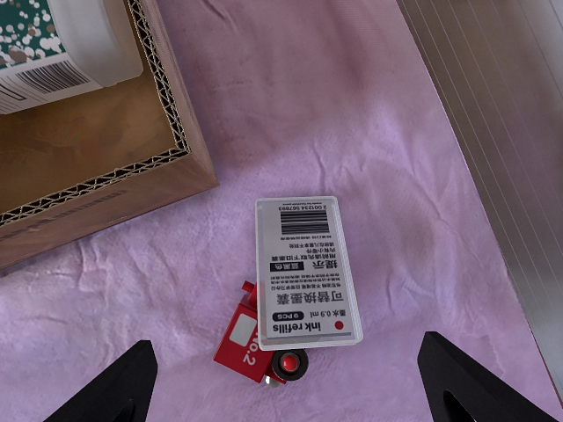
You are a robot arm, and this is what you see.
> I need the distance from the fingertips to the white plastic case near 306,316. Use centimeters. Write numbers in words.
six centimetres
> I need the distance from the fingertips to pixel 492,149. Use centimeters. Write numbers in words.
forty-four centimetres
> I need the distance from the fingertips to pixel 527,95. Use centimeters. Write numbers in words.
forty centimetres
